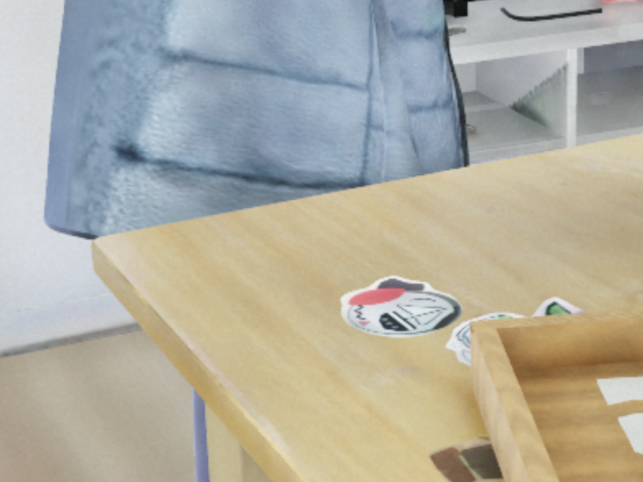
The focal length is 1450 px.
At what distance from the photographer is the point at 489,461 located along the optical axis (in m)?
0.469

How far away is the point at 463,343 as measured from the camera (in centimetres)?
55.8

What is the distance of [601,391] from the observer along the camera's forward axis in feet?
1.623

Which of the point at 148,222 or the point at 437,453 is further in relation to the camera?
the point at 148,222

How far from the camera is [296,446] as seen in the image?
0.487m

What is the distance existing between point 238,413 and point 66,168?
19.67 inches

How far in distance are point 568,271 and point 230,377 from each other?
0.548 ft

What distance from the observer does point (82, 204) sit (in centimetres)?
96.5

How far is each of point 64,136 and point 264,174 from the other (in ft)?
0.476

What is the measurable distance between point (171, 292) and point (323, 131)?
0.359 m

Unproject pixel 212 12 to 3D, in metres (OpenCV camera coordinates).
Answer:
(-0.071, -0.149, 0.945)

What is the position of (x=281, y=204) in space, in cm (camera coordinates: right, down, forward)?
(-2.0, -1.9, 73.1)

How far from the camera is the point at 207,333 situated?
581 millimetres

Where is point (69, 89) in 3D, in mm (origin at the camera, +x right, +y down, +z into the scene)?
(-173, -104, 994)

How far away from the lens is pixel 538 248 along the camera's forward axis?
65.1 centimetres

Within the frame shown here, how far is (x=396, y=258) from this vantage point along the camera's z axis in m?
0.650

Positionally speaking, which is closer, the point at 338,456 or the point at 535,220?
the point at 338,456

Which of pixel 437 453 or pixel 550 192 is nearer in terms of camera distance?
pixel 437 453

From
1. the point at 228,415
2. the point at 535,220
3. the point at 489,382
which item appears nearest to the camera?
the point at 489,382

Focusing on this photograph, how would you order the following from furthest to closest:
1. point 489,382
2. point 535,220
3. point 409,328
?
point 535,220 → point 409,328 → point 489,382

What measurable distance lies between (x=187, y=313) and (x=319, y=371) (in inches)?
3.28

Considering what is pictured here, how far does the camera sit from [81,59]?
3.242 feet

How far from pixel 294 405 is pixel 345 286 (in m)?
0.114
